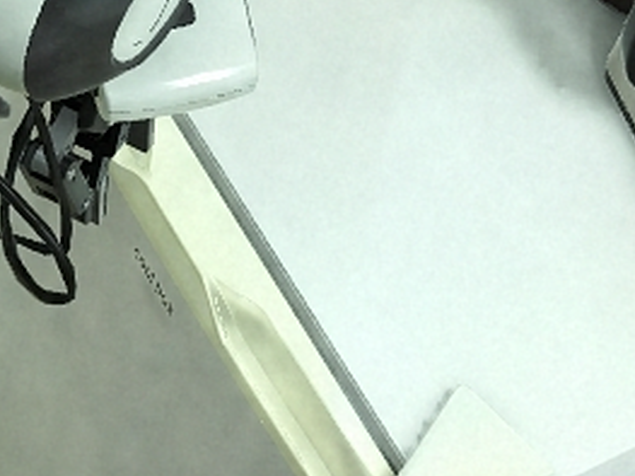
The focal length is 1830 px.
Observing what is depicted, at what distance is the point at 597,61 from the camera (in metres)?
1.26

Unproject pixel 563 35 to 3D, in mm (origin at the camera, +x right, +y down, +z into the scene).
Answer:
(171, -141, 1263)

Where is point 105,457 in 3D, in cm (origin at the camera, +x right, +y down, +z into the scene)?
(-14.8, 15.3, 129.8)

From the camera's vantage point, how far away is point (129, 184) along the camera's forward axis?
112.0 centimetres

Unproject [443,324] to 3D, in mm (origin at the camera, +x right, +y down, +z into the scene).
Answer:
(75, 52, 1097)

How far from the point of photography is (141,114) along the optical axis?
71.9 cm

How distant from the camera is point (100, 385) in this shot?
1264 millimetres

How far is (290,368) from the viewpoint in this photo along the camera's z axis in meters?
1.06

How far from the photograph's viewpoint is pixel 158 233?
3.626ft

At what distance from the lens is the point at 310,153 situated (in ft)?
3.76

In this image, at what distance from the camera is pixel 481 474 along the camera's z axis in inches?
40.56

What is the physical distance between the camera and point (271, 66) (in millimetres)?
1178
